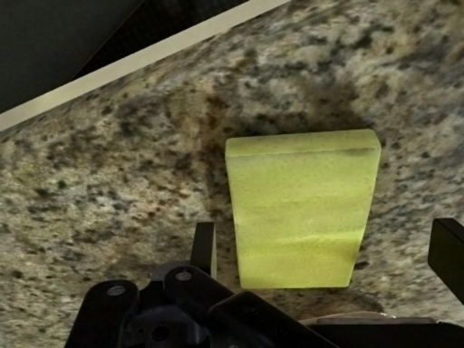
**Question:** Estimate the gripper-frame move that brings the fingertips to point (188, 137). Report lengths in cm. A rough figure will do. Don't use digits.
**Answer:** Left six centimetres, up four centimetres, forward two centimetres.

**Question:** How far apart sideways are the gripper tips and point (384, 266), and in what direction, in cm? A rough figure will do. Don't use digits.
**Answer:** Right six centimetres.

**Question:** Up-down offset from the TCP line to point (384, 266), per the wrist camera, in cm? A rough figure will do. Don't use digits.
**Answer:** Down six centimetres.

